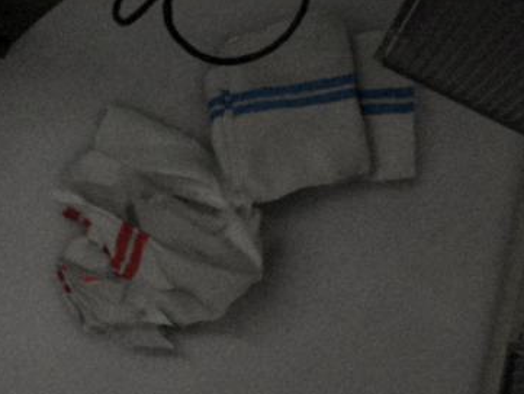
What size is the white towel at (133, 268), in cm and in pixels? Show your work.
Real size: about 20.8 cm
Edge pixels: (91, 332), (211, 152)
Apparent size = sqrt((211 - 91)^2 + (332 - 152)^2) = 216 px
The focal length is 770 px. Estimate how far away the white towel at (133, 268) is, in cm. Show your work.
Distance = focal length * real size / apparent size = 770 * 20.8 / 216 = 74.1 cm
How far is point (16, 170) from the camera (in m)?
0.779
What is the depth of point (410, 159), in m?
0.738
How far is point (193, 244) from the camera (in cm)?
68.7
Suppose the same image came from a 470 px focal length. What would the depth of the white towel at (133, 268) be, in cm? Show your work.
Distance = focal length * real size / apparent size = 470 * 20.8 / 216 = 45.3 cm
